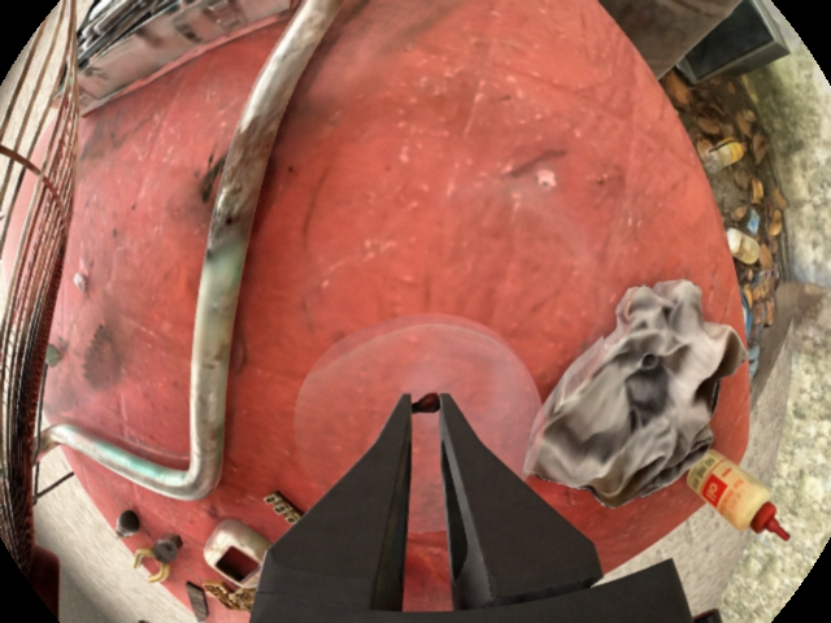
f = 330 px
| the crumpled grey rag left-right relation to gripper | Right |
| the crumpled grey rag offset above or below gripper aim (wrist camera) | 4.8 cm down |
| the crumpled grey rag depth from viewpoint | 15.7 cm |
